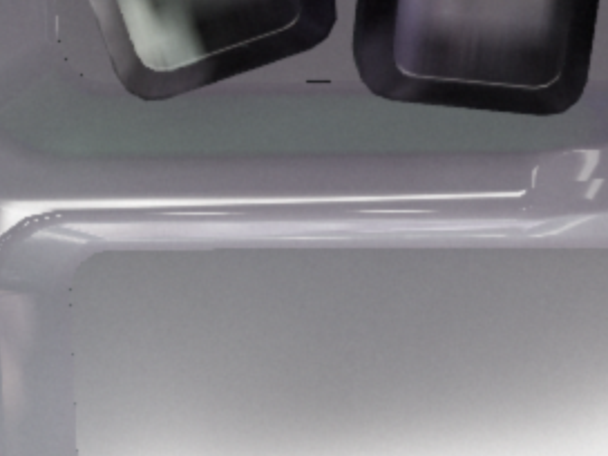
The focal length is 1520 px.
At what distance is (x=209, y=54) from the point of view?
9.3 cm

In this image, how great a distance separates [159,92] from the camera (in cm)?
9.6

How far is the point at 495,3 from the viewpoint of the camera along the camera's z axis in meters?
0.093

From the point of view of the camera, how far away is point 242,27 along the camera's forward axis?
0.304 feet

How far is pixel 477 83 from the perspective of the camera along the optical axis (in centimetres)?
9.4

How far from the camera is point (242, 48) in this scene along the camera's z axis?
0.095 meters
